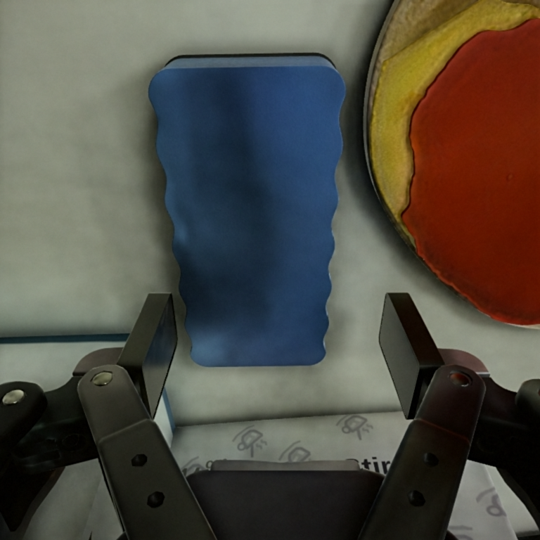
With a tolerance of 5.1 cm, is the gripper pointed at the point at (360, 77)? Answer: No
alignment move for the point at (363, 261)? Round it. Answer: Right 3 cm / up 1 cm
In this picture, how far from the camera is the point at (356, 77)? Round it. Answer: 13 cm
how far left or right do the fingers have to go to be in line with the point at (356, 77)
Round it. Answer: Right 2 cm
From the tips of the fingers, how far forward along the approach axis is the point at (360, 77)? Round it. Answer: 1 cm
What vertical offset, in the gripper frame, lies between the point at (356, 77) and the gripper's approach axis? Round it. Answer: Up 7 cm
